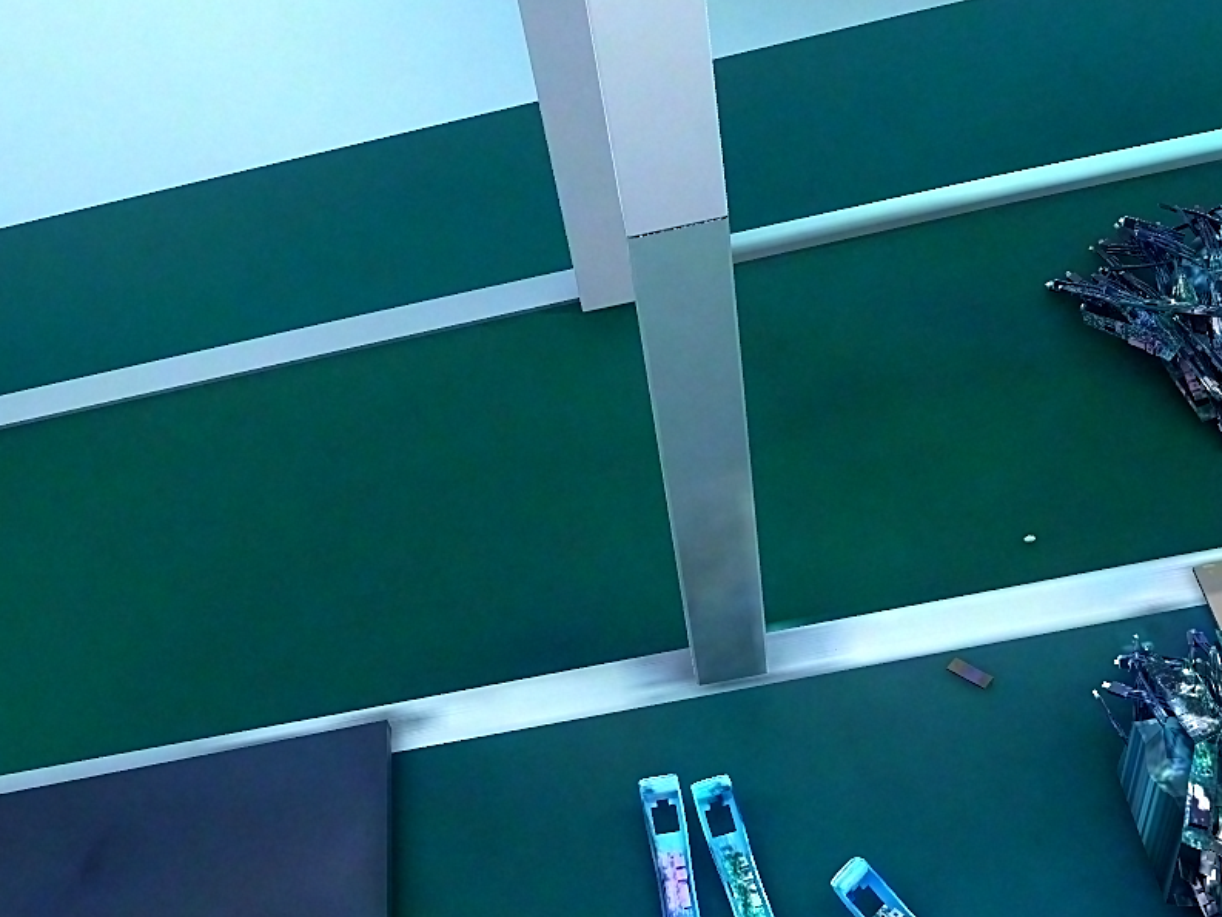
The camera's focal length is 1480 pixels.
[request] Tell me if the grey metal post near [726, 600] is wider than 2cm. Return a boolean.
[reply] true
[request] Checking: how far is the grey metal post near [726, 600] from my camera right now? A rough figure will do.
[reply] 101cm
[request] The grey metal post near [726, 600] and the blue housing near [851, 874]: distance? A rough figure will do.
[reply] 20cm
